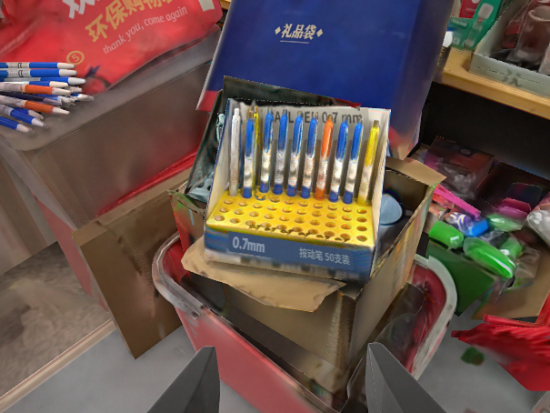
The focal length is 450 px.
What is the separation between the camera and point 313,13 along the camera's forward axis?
548mm

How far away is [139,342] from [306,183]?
20.47 inches

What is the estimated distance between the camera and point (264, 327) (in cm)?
62.8

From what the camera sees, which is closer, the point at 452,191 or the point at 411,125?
the point at 411,125

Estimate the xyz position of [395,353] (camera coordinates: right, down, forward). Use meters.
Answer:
(0.147, 0.180, 0.552)

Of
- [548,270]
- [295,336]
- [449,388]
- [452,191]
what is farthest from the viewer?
[449,388]

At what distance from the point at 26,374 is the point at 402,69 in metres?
0.845

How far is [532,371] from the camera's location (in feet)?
1.736

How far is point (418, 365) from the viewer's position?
56.7 centimetres

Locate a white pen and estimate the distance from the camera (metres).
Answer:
(235, 159), 0.484 metres

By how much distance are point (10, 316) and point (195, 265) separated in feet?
2.247

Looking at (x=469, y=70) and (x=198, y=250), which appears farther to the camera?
(x=469, y=70)

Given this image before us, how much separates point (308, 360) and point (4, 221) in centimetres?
60.7

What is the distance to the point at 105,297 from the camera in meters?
0.720

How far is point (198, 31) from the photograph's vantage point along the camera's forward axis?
0.640 m

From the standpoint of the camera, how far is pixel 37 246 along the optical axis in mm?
896

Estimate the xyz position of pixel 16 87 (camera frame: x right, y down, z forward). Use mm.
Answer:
(-308, -141, 541)

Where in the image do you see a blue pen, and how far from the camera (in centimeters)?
(27, 73), 55.5 centimeters

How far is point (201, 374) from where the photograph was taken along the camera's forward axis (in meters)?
0.089
